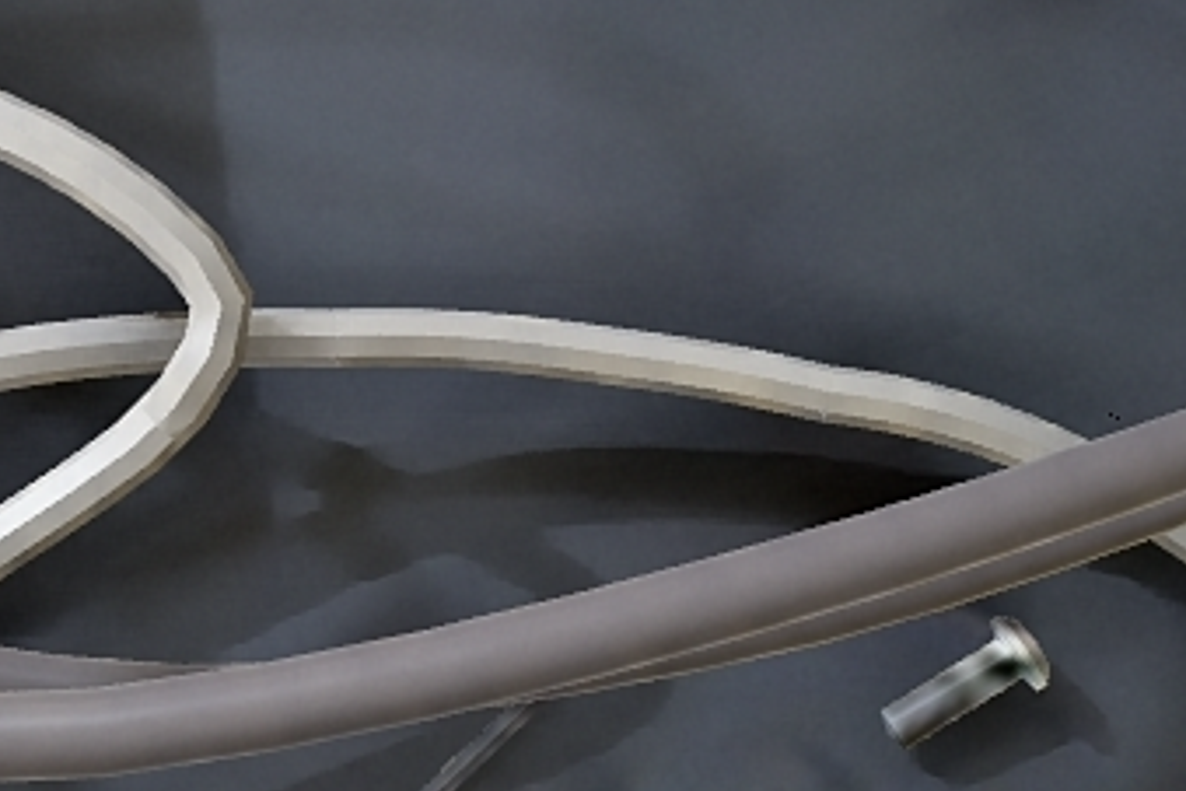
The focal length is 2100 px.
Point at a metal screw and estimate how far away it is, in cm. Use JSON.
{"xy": [904, 719], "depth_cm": 14.8}
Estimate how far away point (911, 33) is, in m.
0.160
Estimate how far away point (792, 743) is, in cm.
15.3
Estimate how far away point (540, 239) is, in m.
0.158
